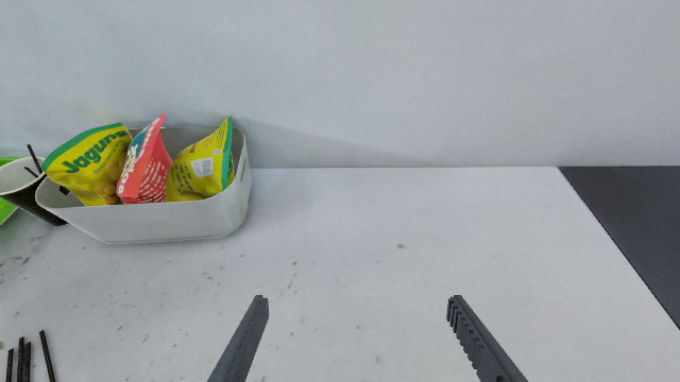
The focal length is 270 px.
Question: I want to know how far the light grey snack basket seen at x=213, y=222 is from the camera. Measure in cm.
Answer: Close to 38.7 cm.

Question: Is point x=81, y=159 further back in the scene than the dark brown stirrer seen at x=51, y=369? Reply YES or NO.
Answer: YES

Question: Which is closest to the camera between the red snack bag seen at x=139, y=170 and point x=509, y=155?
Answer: The red snack bag seen at x=139, y=170.

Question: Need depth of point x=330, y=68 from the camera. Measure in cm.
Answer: That's 38.1 cm.

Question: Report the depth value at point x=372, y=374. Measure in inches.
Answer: 12.3 in.

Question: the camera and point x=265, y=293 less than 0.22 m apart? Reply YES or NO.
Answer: NO

